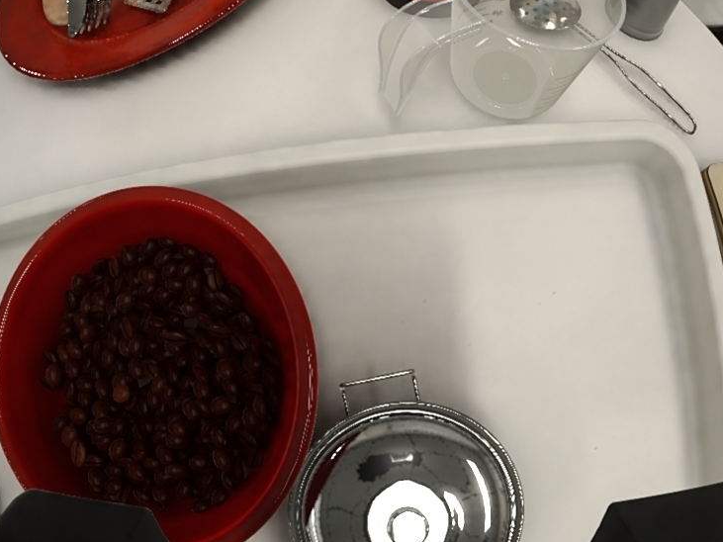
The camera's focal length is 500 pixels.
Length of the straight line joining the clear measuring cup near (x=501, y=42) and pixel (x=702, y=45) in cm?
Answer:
approximately 21.1 centimetres
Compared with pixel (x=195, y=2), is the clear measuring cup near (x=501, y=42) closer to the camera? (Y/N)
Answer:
Y
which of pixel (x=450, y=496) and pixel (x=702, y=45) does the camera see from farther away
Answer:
pixel (x=702, y=45)
